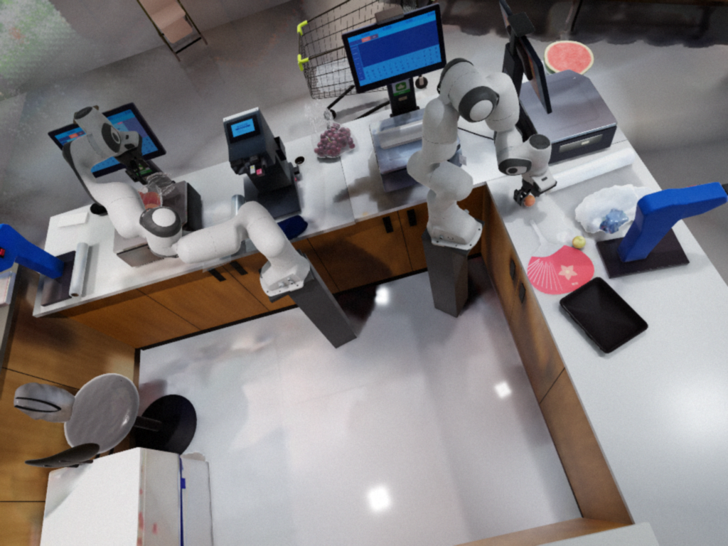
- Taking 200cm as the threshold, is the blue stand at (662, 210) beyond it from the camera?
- No
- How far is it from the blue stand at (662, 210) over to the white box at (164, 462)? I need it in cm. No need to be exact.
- It's about 222cm.
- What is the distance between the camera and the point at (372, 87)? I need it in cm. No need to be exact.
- Depth: 185cm.
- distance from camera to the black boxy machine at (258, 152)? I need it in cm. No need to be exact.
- 176cm or so.
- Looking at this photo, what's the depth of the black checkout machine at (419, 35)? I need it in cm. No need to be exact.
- Approximately 173cm.
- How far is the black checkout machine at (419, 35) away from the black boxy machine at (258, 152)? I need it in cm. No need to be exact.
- The distance is about 78cm.
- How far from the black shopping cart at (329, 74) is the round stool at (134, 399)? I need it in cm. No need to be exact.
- Straight line: 225cm.
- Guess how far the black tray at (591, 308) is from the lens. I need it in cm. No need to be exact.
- That's 158cm.
